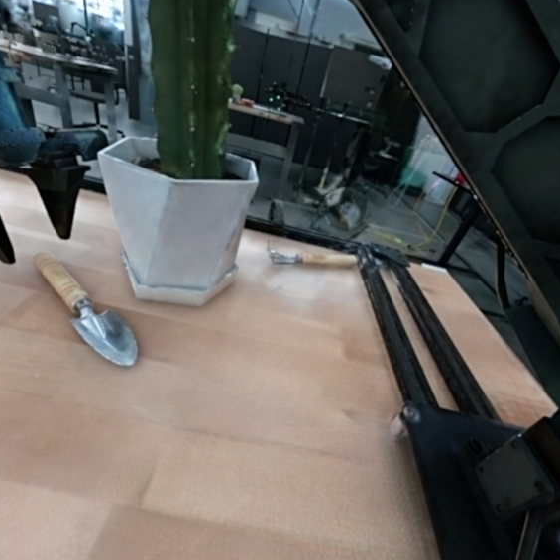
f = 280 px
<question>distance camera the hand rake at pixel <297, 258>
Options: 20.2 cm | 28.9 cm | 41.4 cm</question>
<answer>41.4 cm</answer>
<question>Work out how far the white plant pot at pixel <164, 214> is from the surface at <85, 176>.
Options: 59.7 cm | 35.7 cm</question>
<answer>35.7 cm</answer>
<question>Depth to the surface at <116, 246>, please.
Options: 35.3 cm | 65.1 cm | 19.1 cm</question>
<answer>35.3 cm</answer>
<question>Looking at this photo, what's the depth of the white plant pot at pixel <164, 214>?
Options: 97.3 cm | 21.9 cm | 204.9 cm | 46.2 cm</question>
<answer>21.9 cm</answer>
